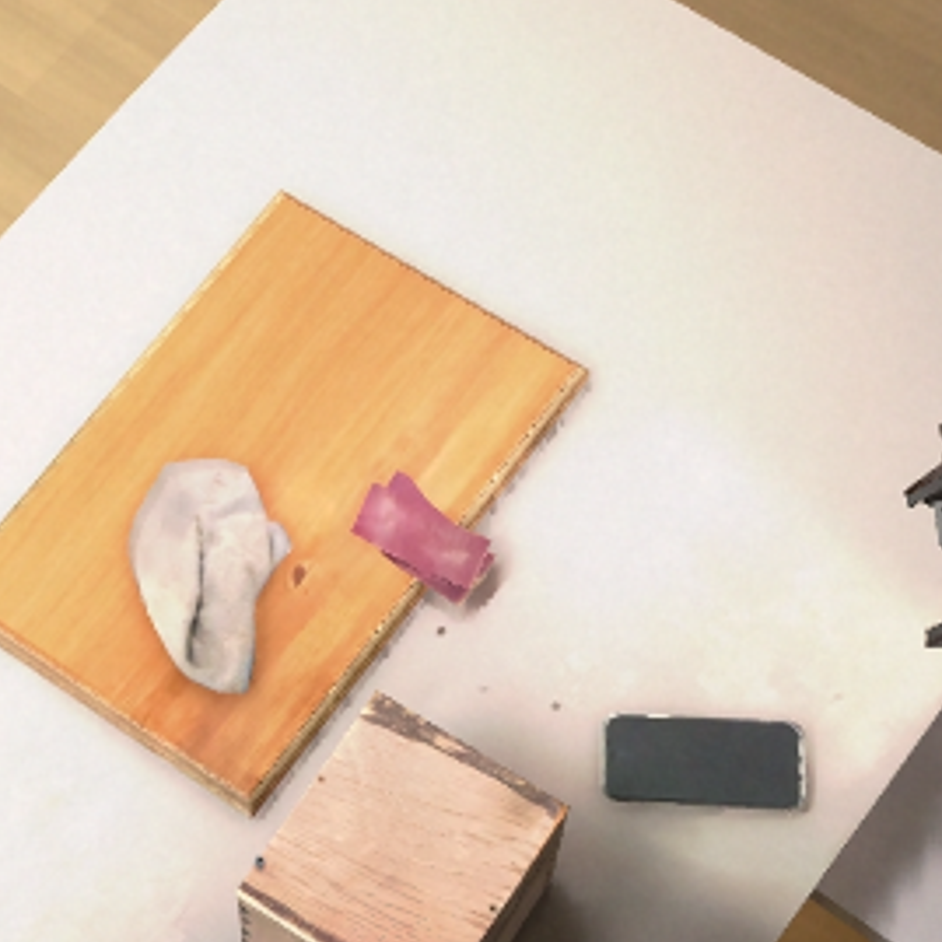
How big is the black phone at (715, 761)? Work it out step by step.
Real span ≈ 14.0 cm
Edge pixels: (603, 756), (805, 766)
Span in pixels = √((805 − 603)² + (766 − 756)²) = 202 px
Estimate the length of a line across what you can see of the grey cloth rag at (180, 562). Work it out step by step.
Real span ≈ 10.2 cm
Edge pixels: (129, 547), (262, 588)
Span in pixels = √((262 − 129)² + (588 − 547)²) = 139 px
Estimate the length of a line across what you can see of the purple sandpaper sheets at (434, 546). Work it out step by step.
Real span ≈ 10.7 cm
Edge pixels: (368, 495), (480, 581)
Span in pixels = √((480 − 368)² + (581 − 495)²) = 141 px
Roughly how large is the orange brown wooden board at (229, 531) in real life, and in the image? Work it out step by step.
Real span ≈ 43.6 cm
Edge pixels: (93, 710), (427, 274)
Span in pixels = √((427 − 93)² + (710 − 274)²) = 549 px
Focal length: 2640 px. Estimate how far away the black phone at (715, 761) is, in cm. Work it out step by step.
Distance from the camera = focal length × real span ÷ span in pixels = 2640 × 14.0 ÷ 202 = 183.0 cm
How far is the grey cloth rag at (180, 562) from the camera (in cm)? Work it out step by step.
Distance from the camera = focal length × real span ÷ span in pixels = 2640 × 10.2 ÷ 139 = 193.7 cm
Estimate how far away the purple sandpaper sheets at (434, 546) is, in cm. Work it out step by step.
Distance from the camera = focal length × real span ÷ span in pixels = 2640 × 10.7 ÷ 141 = 200.3 cm
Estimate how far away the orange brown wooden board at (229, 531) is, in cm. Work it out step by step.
Distance from the camera = focal length × real span ÷ span in pixels = 2640 × 43.6 ÷ 549 = 209.7 cm
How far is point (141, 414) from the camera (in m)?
2.018
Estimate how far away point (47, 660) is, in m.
1.936
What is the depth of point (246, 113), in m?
2.162
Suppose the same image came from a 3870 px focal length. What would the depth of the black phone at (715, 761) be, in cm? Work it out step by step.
Distance from the camera = focal length × real span ÷ span in pixels = 3870 × 14.0 ÷ 202 = 268.2 cm
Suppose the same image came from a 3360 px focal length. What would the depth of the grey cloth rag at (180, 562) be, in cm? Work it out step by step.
Distance from the camera = focal length × real span ÷ span in pixels = 3360 × 10.2 ÷ 139 = 246.6 cm
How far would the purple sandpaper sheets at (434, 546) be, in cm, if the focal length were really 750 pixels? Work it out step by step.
Distance from the camera = focal length × real span ÷ span in pixels = 750 × 10.7 ÷ 141 = 56.9 cm
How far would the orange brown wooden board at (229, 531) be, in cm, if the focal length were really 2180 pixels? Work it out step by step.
Distance from the camera = focal length × real span ÷ span in pixels = 2180 × 43.6 ÷ 549 = 173.1 cm
